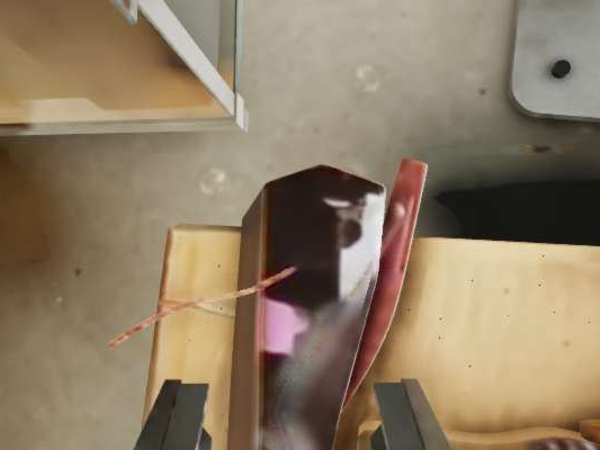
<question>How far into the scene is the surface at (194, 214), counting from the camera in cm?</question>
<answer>68.3 cm.</answer>
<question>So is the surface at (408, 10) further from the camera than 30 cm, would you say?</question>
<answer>yes</answer>
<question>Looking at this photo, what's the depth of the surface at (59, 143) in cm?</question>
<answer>It's 71.2 cm away.</answer>
